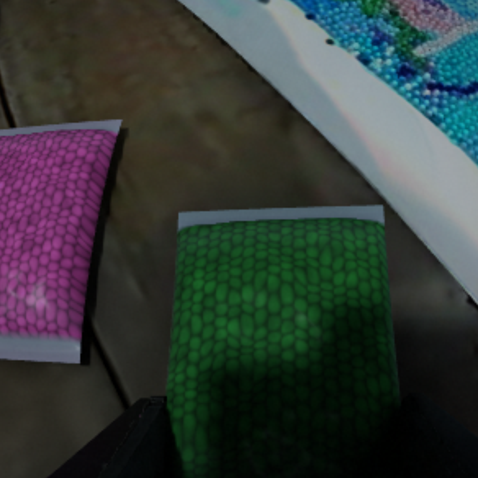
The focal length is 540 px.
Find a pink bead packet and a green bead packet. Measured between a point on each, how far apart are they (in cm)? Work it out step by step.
Pink bead packet: pixel (30, 254), depth ≈ 11.6 cm
Green bead packet: pixel (259, 284), depth ≈ 9.8 cm
Difference in the image plane ≈ 5.4 cm
Depth difference = 11.6 - 9.8 = 1.8 cm
Straight-line distance = √(difference in the image plane² + depth difference²) = √(5.4² + 1.8²) = 5.7 cm
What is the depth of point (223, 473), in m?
0.083
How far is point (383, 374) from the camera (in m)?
0.092
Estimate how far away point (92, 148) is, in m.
0.134
